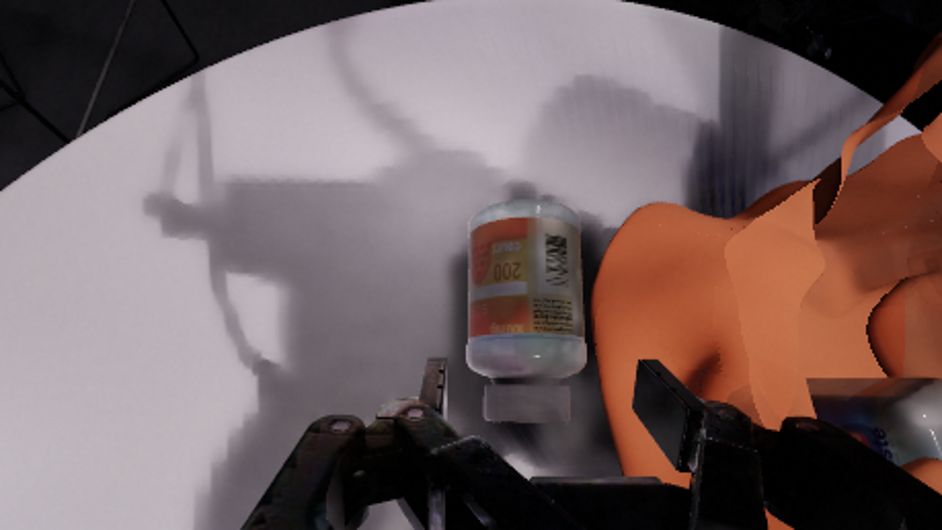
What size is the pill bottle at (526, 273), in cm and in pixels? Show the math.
True size ≈ 8.1 cm
Edges: (526, 199), (526, 385)
Size in the image = 385 - 199 = 186 px
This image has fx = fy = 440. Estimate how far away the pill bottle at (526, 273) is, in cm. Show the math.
Depth = focal length × true size / size in the image = 440 × 8.1 / 186 = 19.2 cm
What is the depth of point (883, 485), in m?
0.09
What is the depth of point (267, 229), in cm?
22.1
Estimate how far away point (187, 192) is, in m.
0.21
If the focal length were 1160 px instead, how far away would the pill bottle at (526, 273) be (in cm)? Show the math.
Depth = focal length × true size / size in the image = 1160 × 8.1 / 186 = 50.5 cm
